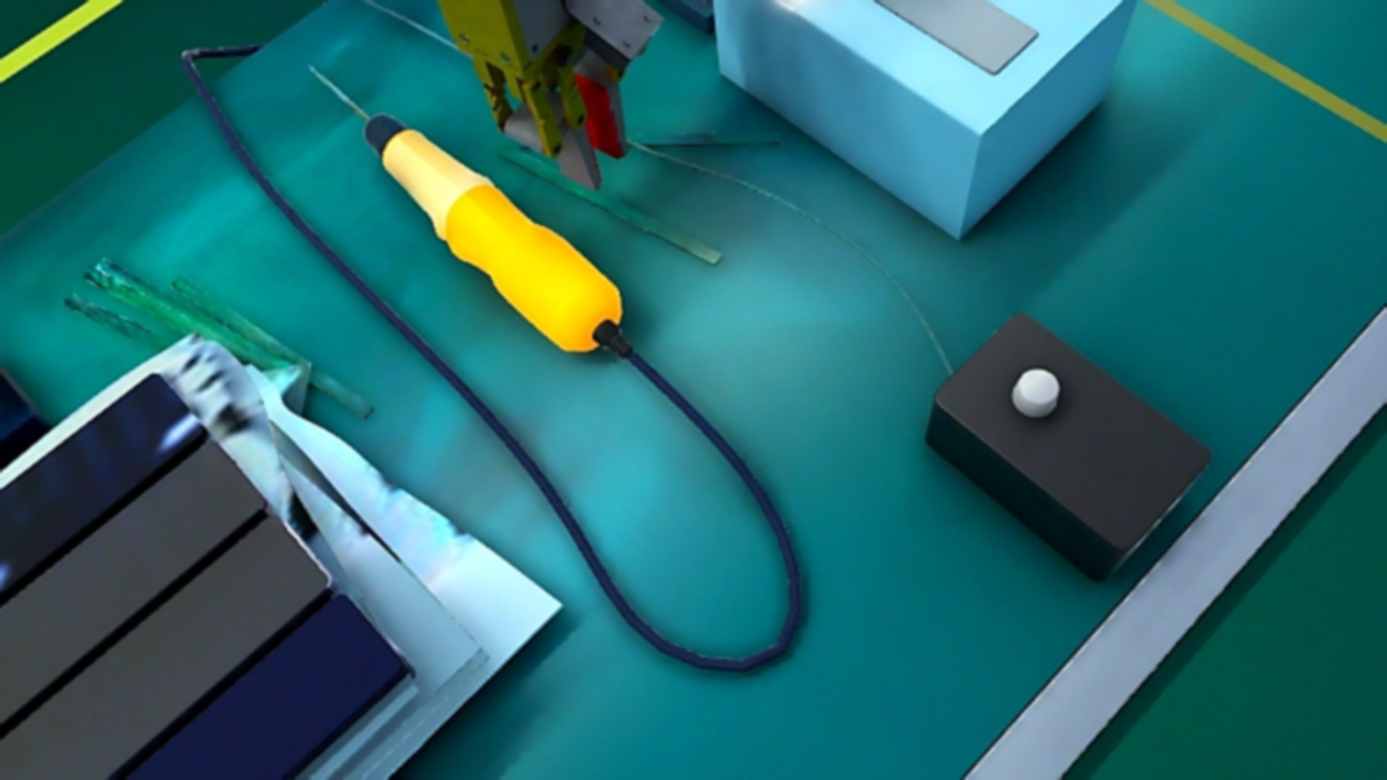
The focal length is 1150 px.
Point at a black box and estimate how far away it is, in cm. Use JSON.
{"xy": [1088, 459], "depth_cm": 51.4}
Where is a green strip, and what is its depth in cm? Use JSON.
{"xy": [623, 210], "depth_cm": 65.3}
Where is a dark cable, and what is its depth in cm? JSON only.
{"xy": [569, 519], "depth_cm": 56.8}
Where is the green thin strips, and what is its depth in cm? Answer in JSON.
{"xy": [199, 318], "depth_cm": 64.5}
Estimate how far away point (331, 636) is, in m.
0.488
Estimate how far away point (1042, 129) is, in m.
0.613
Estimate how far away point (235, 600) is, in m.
0.499
